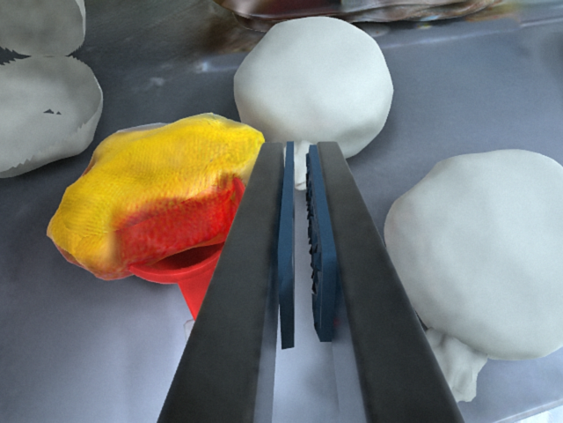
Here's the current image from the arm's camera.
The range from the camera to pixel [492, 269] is 3.9 in.
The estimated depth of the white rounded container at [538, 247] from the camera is 3.9 in.
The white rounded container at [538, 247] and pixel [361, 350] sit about 4.0 in from each other.
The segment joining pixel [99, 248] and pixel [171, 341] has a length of 2.0 in.
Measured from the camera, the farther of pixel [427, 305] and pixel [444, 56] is pixel [444, 56].
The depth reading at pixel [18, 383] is 5.2 in.
